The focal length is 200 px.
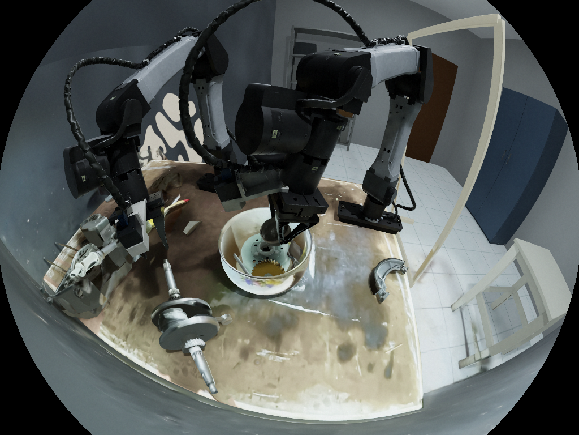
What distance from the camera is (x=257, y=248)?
0.414 meters

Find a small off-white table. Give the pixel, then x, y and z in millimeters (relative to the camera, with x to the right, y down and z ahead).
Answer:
(479,287), at (1219, 447, 829)

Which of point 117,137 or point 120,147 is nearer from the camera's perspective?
point 117,137

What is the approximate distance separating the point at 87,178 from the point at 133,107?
0.372 ft

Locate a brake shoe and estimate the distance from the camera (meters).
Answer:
(379, 271), 0.417 meters

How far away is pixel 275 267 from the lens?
1.184 feet

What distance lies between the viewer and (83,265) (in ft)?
0.642

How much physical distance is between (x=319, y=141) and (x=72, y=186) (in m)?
0.334

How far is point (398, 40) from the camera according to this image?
21.0 centimetres

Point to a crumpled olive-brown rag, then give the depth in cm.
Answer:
[176,178], 65.6 cm

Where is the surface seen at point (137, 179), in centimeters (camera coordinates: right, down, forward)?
(-23.6, -5.8, 24.8)

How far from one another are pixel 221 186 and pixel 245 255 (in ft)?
0.658

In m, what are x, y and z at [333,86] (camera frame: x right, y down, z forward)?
(0.045, -0.135, 0.176)

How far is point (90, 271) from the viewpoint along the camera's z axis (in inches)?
11.20

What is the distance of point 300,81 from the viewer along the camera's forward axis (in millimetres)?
206

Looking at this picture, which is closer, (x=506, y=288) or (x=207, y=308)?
(x=207, y=308)

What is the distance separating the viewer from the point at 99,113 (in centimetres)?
17.6

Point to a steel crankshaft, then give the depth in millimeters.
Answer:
[176, 326], 214 millimeters

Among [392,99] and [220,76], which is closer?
[392,99]

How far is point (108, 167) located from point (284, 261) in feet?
1.158

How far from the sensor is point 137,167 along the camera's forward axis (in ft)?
0.816

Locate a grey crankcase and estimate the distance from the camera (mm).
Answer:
(102, 255), 254 mm
